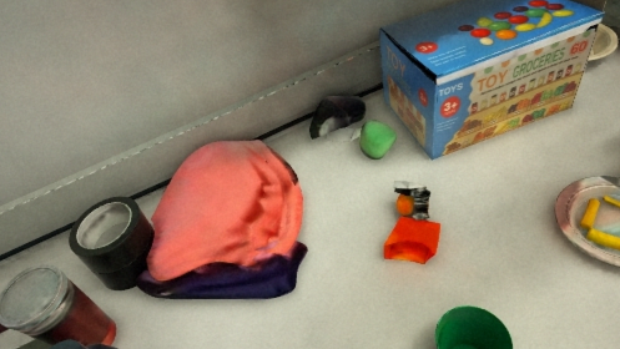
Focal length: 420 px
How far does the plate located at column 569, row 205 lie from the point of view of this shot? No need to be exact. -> 62 centimeters
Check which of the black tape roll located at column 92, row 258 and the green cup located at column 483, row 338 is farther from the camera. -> the black tape roll
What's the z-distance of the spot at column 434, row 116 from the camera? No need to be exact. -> 67 centimeters
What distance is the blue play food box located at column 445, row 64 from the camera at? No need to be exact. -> 64 centimeters
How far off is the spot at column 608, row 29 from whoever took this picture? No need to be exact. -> 84 centimeters
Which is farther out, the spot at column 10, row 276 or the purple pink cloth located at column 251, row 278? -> the spot at column 10, row 276
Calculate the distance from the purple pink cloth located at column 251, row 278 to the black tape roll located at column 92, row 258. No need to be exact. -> 24 centimeters
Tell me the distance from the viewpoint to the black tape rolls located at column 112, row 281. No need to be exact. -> 66 centimeters
